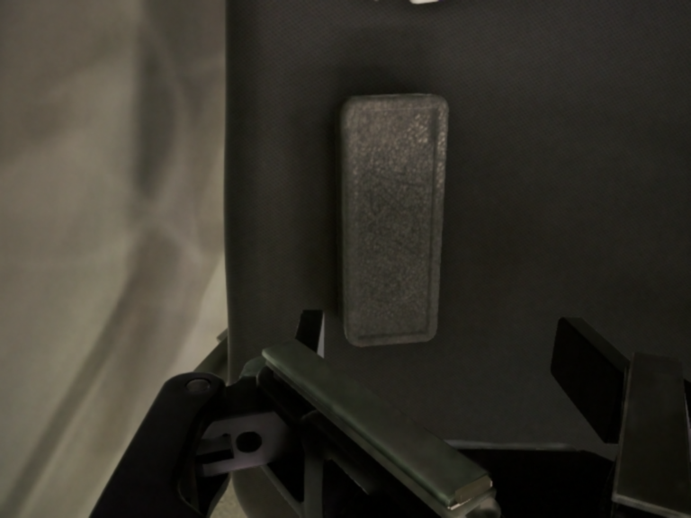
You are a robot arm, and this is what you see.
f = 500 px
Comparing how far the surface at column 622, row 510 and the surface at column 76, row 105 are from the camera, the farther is the surface at column 76, row 105.
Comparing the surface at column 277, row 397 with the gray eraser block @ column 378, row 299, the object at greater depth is the gray eraser block @ column 378, row 299.
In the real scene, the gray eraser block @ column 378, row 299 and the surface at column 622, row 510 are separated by 0.187 m, point to point.
